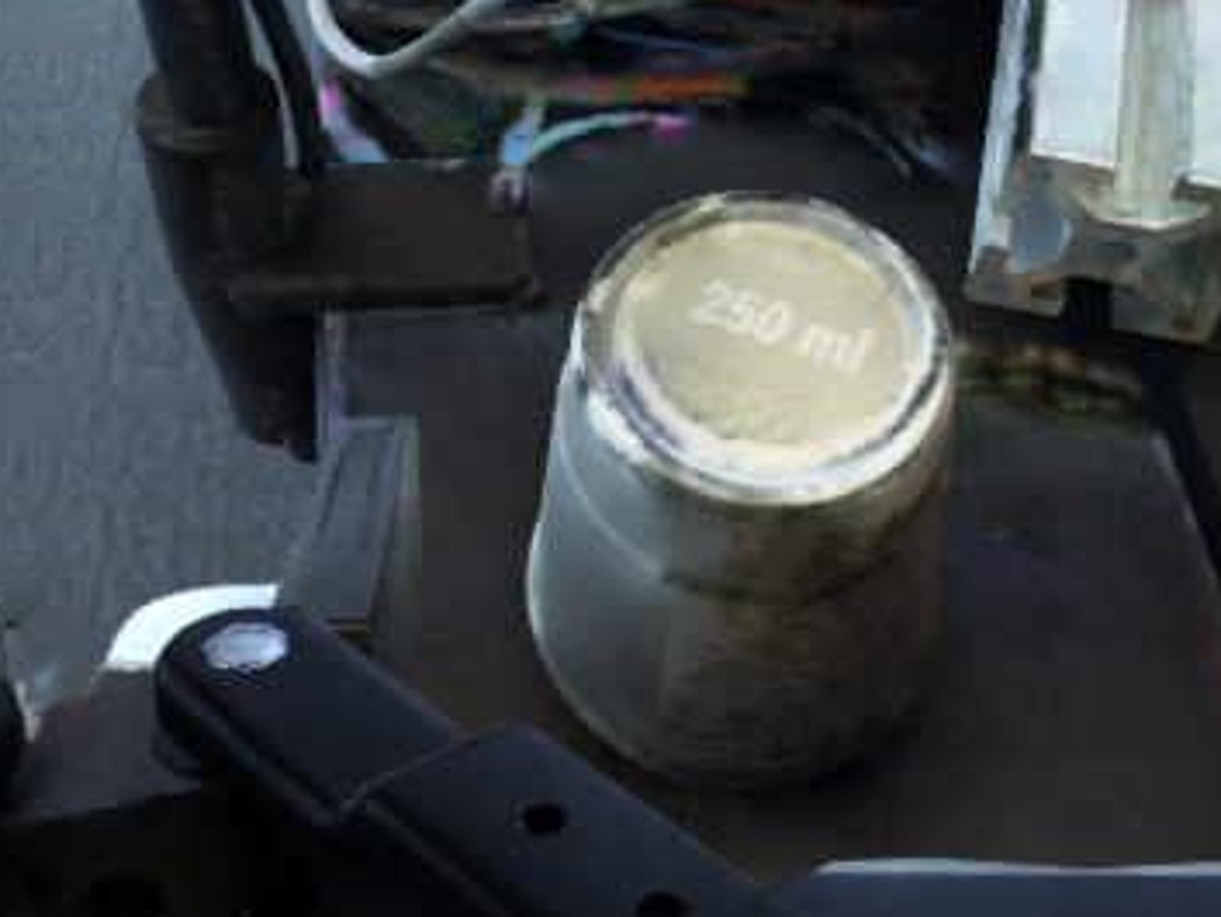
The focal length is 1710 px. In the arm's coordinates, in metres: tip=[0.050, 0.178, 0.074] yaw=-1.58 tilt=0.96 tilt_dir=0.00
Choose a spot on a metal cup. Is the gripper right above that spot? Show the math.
Metal cup: at (738, 579)
Going straight down, the gripper lands at: (769, 798)
Gap right in the picture ≈ -0.008 m
Gap up in the picture ≈ 0.008 m
Picture right, in the arm's axes = (cos(yaw), sin(yaw)) = (cos(-1.58), sin(-1.58)) = (-0.009, -1.000)
Picture up, in the arm's axes = (-sin(yaw), cos(yaw)) = (1.000, -0.009)
Move = gap right × picture right + gap up × picture up = -0.008 × (-0.009, -1.000) + 0.008 × (1.000, -0.009) = (0.008, 0.008) m
Target = tip + move = (0.050, 0.178) + (0.008, 0.008) = (0.058, 0.186) m
Distance to move = √(0.008² + 0.008²) = 0.011 m
Lined up (within 0.02 m)? 0.011 < 0.02, so yes
